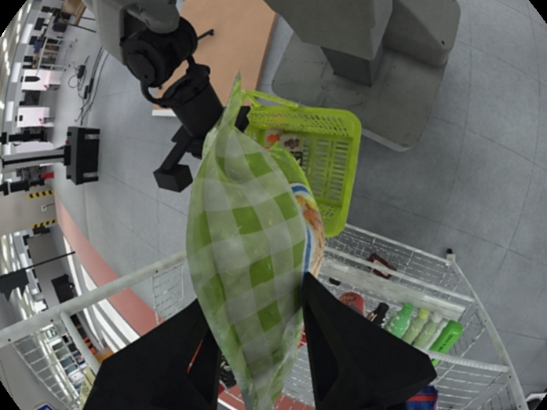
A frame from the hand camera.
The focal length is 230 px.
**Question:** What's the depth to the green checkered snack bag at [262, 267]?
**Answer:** 8.1 cm

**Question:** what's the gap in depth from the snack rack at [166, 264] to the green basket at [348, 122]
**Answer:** 6.9 cm

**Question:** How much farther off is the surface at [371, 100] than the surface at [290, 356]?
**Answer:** 45.5 cm

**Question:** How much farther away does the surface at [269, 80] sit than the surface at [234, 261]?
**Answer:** 86.0 cm

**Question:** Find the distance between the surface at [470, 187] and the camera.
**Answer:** 63.7 cm

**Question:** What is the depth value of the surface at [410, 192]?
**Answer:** 75.7 cm

